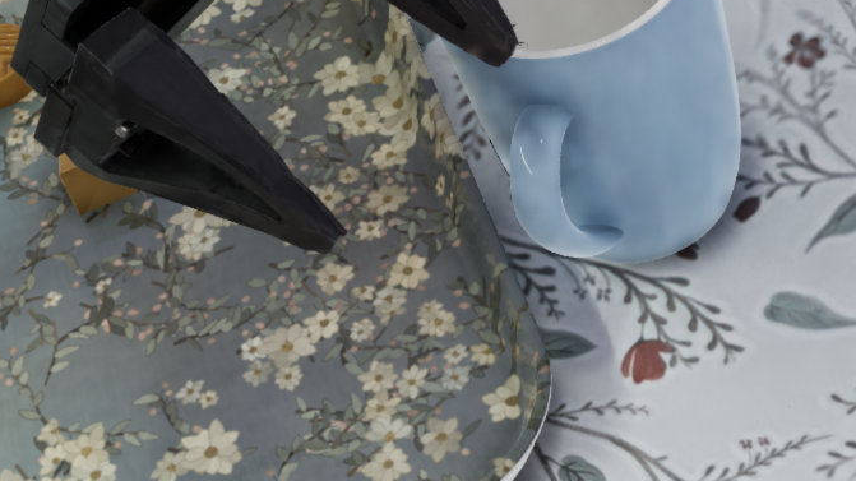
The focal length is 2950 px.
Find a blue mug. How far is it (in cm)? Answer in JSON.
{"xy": [647, 170], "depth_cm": 87.6}
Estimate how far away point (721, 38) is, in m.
0.874
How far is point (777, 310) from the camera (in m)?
0.897
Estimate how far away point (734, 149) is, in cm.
90.6
